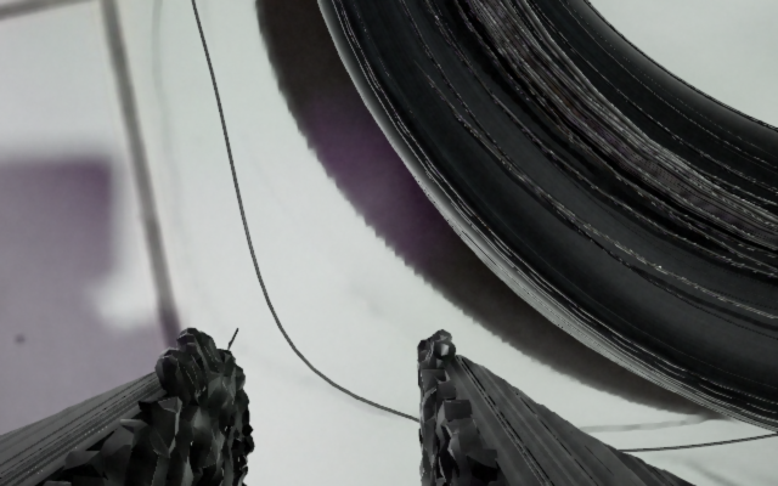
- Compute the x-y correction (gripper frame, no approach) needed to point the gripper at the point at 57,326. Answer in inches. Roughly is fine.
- Left: 4 in; down: 3 in.
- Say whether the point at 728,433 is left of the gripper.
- No.
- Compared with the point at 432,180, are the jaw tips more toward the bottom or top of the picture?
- Bottom.
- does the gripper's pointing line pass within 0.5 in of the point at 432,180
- No.
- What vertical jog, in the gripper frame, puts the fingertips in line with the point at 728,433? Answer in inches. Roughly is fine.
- Down: 4 in.
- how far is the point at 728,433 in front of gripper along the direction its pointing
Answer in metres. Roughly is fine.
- 0.15 m.
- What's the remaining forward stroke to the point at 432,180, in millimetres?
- 127 mm.
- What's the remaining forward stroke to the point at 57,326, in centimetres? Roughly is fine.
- 17 cm.
